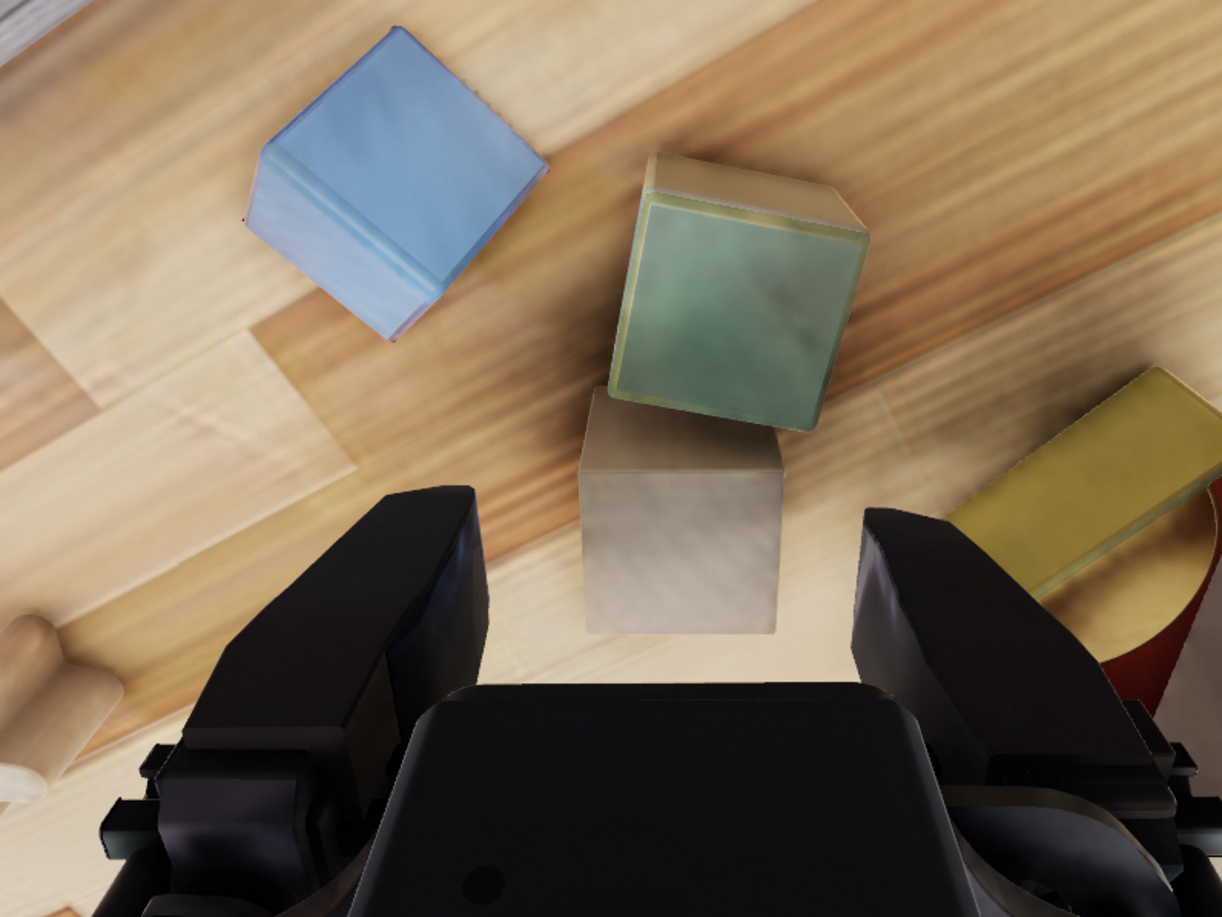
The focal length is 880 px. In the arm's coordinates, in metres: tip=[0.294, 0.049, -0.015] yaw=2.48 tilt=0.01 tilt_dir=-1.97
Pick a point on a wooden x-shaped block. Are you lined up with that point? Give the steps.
Wooden x-shaped block: pixel (11, 725)
Spot straight below the gripper: (671, 533)
Gap right in the picture: about -0.120 m
Gap up in the picture: about -0.051 m
Picture right, in the arm's axes = (cos(yaw), sin(yaw)) = (cos(2.48), sin(2.48)) = (-0.789, 0.614)
Picture up, in the arm's axes = (-sin(yaw), cos(yaw)) = (-0.614, -0.789)
Move = gap right * picture right + gap up * picture up = -0.120 * (-0.789, 0.614) + (-0.051) * (-0.614, -0.789) = (0.126, -0.033) m
Target = tip + move = (0.294, 0.049) + (0.126, -0.033) = (0.420, 0.016) m
Length of the move = sqrt(0.126^2 + (-0.033)^2) = 0.130 m
Lined up (within 0.02 m)? 0.130 >= 0.02, so no
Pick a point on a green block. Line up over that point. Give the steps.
Green block: pixel (733, 271)
Spot straight below the gripper: (671, 533)
Gap right in the picture: about 0.007 m
Gap up in the picture: about 0.040 m
Picture right, in the arm's axes = (cos(yaw), sin(yaw)) = (cos(2.48), sin(2.48)) = (-0.789, 0.614)
Picture up, in the arm's axes = (-sin(yaw), cos(yaw)) = (-0.614, -0.789)
Move = gap right * picture right + gap up * picture up = 0.007 * (-0.789, 0.614) + 0.040 * (-0.614, -0.789) = (-0.030, -0.027) m
Target = tip + move = (0.294, 0.049) + (-0.030, -0.027) = (0.264, 0.022) m
Length of the move = sqrt((-0.030)^2 + (-0.027)^2) = 0.040 m
Lined up to begin with (within 0.02 m)? 0.040 >= 0.02, so no
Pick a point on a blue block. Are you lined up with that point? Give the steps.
Blue block: pixel (439, 160)
Spot straight below the gripper: (671, 533)
Gap right in the picture: about -0.034 m
Gap up in the picture: about 0.050 m
Picture right, in the arm's axes = (cos(yaw), sin(yaw)) = (cos(2.48), sin(2.48)) = (-0.789, 0.614)
Picture up, in the arm's axes = (-sin(yaw), cos(yaw)) = (-0.614, -0.789)
Move = gap right * picture right + gap up * picture up = -0.034 * (-0.789, 0.614) + 0.050 * (-0.614, -0.789) = (-0.004, -0.060) m
Target = tip + move = (0.294, 0.049) + (-0.004, -0.060) = (0.290, -0.011) m
Length of the move = sqrt((-0.004)^2 + (-0.060)^2) = 0.060 m
Lined up (within 0.02 m)? 0.060 >= 0.02, so no
